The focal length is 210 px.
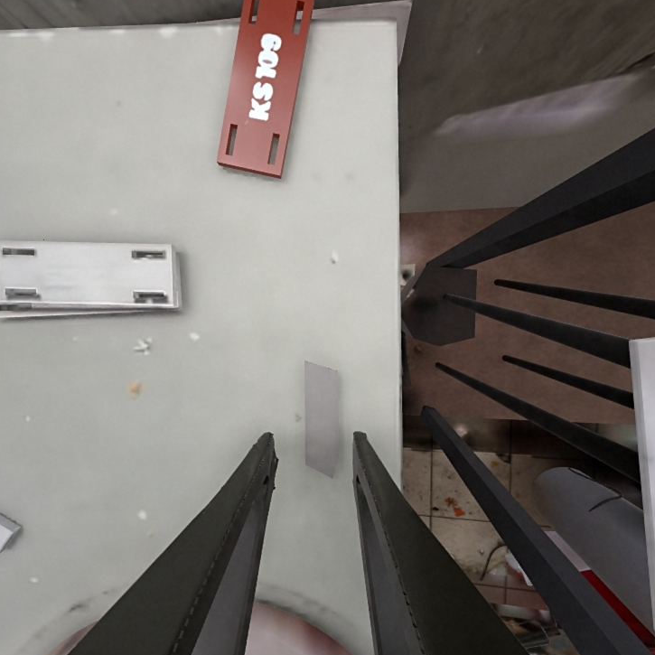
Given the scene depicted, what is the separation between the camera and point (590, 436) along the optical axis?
0.212 metres

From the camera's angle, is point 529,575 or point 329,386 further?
point 529,575

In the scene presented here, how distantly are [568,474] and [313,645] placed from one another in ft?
3.831

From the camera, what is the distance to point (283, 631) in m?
0.101

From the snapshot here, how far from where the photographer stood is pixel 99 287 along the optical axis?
0.089 m

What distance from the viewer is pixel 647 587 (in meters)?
0.522

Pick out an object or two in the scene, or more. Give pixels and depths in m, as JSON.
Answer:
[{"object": "small flat strip", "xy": [320, 405], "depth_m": 0.100}, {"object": "white slotted plate", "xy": [0, 312], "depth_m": 0.092}]

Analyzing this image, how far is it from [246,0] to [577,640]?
0.613m

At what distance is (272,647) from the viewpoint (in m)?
0.096

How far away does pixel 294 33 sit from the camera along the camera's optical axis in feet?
0.279

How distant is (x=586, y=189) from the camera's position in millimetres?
235

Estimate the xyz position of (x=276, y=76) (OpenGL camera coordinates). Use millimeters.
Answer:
(-22, 106, -86)

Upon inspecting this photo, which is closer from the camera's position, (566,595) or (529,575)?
(566,595)

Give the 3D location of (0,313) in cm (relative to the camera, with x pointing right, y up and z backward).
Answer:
(-14.6, 0.6, -9.2)

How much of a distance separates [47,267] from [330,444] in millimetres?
147

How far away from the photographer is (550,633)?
63.9cm

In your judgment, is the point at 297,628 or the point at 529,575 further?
the point at 529,575

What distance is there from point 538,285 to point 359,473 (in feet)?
2.043
